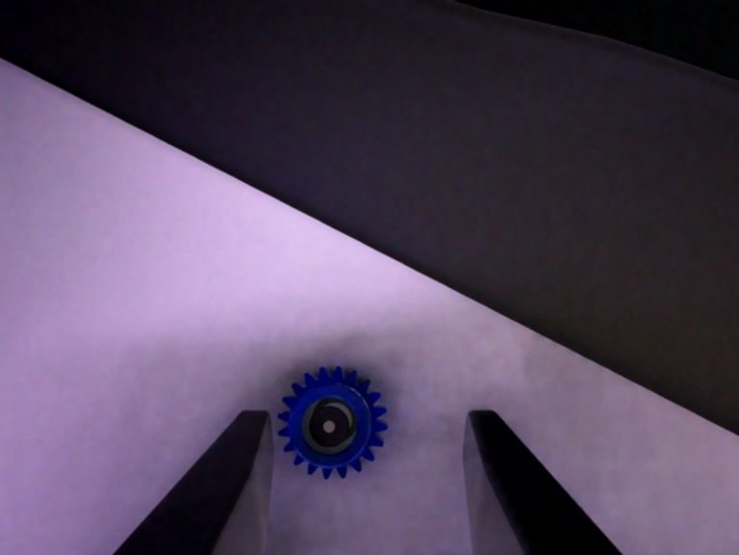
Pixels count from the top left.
**Not the pixel distance, the real one: how far is the spot at 454,79 from the spot at 397,229, in centimeters? Leave out the unit.**
4.1

**Who's closer to the camera, the spot at 723,539 or the spot at 454,79?**
spot at 723,539

**What's the range from the camera to the spot at 688,470, in centimeters? Leave out the unit.**
13.3

**Say the depth of the spot at 344,135. Answer in centimeters. Leave out the unit.**
15.0

**depth from camera for the spot at 397,229
Answer in centimeters. Leave out the unit.**
14.7

**How far away from the viewer does the spot at 343,413 sit, in centimeters? Leave out the unit.**
11.7

**Could you work out the distance between the spot at 343,413 and the spot at 344,135, in centimeters? Leave out the unit.**
6.9

**Please verify whether the lens is less than 7 cm from the spot at 425,521.**
No

